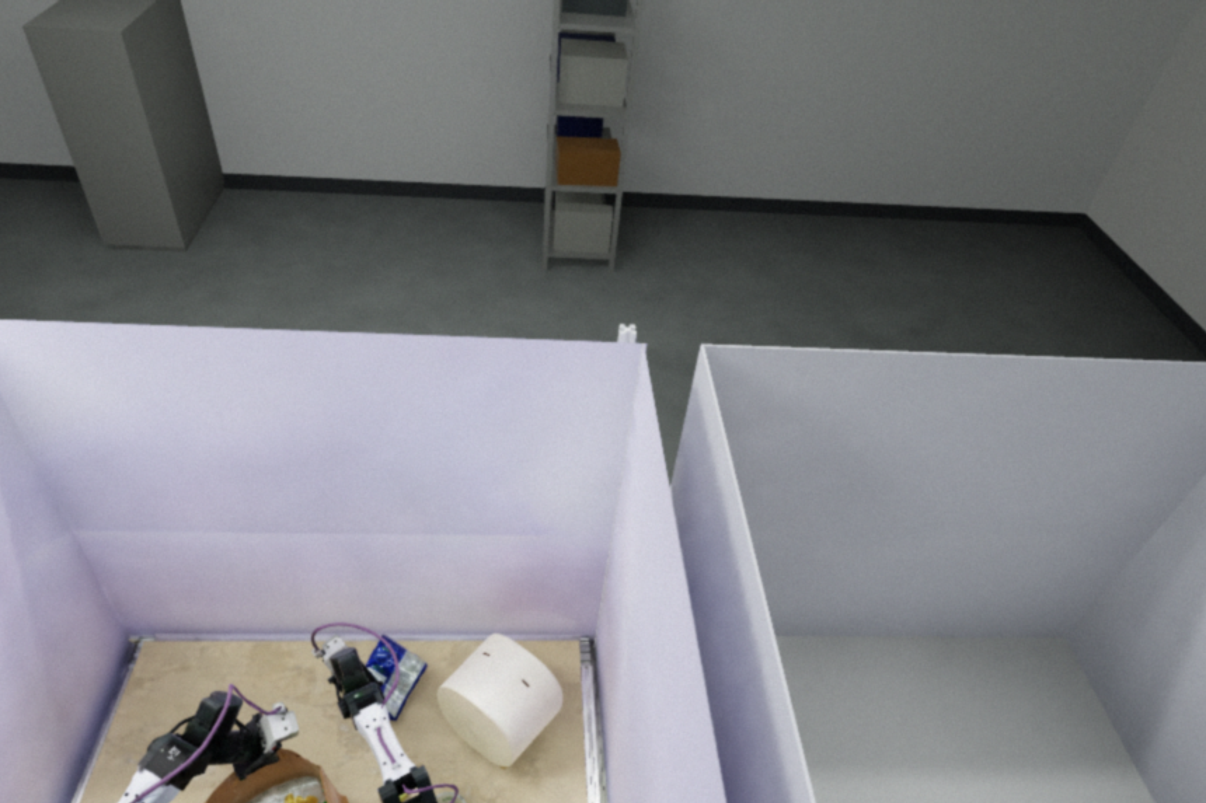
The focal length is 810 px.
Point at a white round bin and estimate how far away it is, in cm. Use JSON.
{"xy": [488, 707], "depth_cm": 172.4}
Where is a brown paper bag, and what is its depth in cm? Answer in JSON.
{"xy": [299, 768], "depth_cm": 165.4}
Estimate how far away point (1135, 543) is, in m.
1.989
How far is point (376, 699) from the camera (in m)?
1.629
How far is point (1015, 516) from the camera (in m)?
1.898
